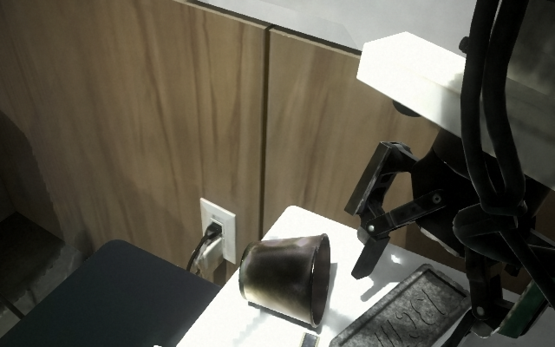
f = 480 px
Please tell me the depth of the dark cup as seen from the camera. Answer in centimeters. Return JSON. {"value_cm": 35.1}
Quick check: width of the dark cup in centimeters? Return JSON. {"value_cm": 5.8}
